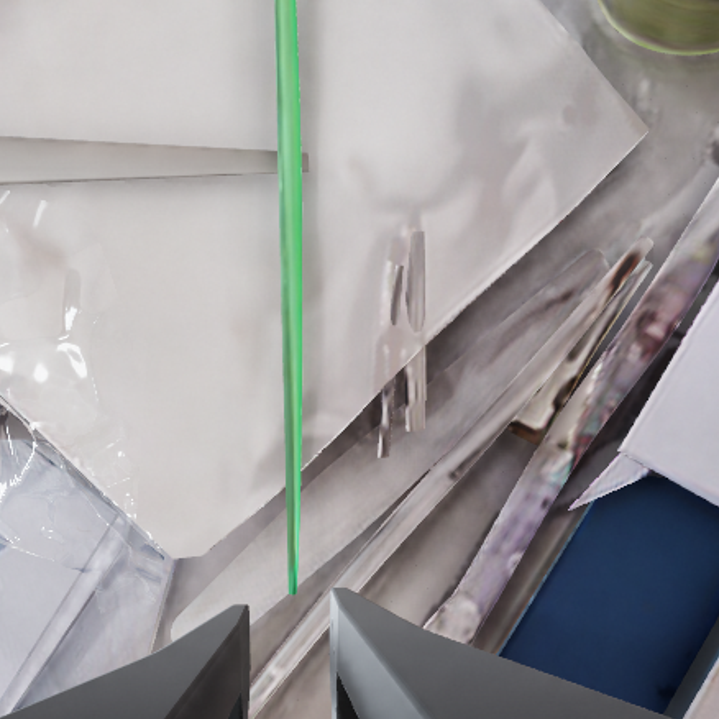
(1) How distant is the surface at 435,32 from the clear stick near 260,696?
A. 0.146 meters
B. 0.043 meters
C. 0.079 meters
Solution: A
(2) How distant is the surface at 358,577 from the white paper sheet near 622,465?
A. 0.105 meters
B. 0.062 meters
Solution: B
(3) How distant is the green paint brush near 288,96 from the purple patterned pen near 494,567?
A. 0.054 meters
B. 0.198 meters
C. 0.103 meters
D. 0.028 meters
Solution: C
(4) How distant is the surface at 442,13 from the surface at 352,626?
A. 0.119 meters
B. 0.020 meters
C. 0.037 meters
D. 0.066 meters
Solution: A
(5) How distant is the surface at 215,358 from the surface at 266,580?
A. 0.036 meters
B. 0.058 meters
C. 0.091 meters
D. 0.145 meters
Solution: B
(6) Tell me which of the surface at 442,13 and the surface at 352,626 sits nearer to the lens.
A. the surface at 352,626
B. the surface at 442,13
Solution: A
